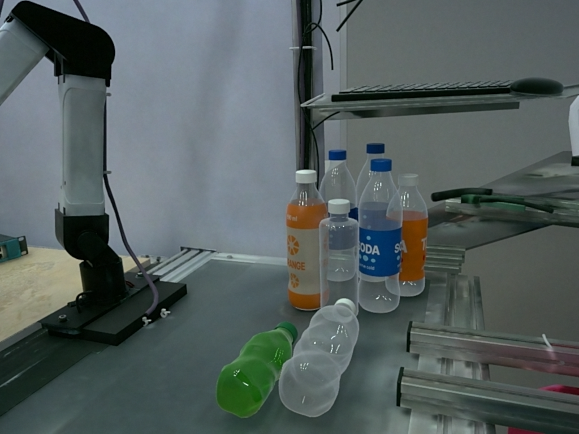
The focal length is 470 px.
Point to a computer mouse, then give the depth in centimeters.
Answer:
(528, 87), 71.9 centimeters

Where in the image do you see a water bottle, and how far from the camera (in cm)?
(332, 285), 66.4 cm

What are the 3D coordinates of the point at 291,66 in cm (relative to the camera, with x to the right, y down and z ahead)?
(0.4, -27.5, 86.2)

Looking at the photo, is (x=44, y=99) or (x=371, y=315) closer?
(x=371, y=315)

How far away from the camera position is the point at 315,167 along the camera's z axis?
86.6 centimetres

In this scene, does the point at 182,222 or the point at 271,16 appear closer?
the point at 271,16

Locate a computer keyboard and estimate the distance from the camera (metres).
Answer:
(410,89), 0.685 metres

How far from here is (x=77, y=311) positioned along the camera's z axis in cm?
69.2

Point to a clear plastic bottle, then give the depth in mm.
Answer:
[324, 343], 509 mm

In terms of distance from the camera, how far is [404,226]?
0.719 m

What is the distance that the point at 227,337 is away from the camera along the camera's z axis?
0.650m

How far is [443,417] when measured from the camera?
48.2 cm

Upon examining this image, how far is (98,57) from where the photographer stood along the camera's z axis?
0.631m

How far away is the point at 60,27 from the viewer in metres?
0.599

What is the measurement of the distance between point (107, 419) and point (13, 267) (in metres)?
0.612

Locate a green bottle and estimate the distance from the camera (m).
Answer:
(234, 395), 0.470 m

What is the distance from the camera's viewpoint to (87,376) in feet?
1.870

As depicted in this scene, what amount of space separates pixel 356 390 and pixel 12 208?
1032mm

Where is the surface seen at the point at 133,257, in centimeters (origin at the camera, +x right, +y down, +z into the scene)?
(-24.1, 6.2, 72.5)

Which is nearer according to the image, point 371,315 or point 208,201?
point 371,315

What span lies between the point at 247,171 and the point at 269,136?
3.42 inches

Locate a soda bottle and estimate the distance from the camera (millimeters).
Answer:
(375, 260), 675 millimeters

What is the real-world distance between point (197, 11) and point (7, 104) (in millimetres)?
543
